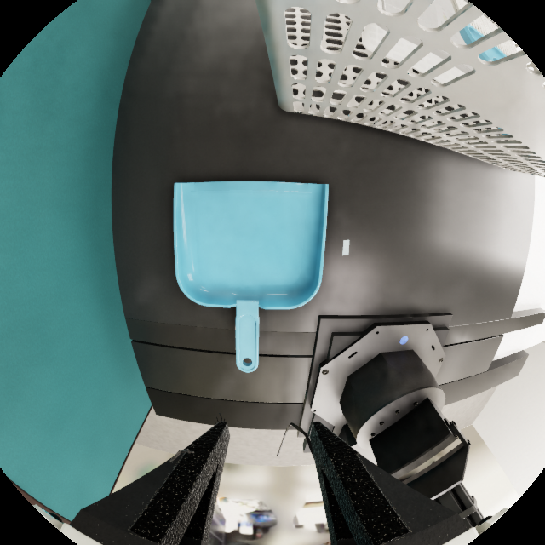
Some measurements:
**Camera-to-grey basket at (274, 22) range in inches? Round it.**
2

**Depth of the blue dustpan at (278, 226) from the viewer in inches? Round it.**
9

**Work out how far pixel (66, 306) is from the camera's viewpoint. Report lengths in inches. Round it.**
10

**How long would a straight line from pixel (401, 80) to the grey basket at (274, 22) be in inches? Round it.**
9

